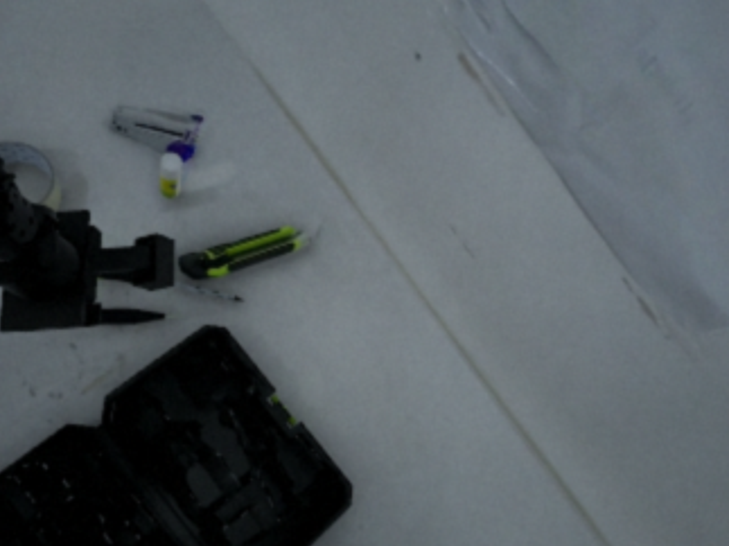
Measure pixel (x=195, y=470) to pixel (x=136, y=526), straight line. Report lengths in m. Just the number.

0.075

Measure pixel (x=278, y=425) to pixel (x=138, y=535), straight line. Report lengths in m. Just the number.

0.168

Measure pixel (x=154, y=265) to pixel (x=172, y=425), straight line. Report lengths in m. Just the number.

0.231

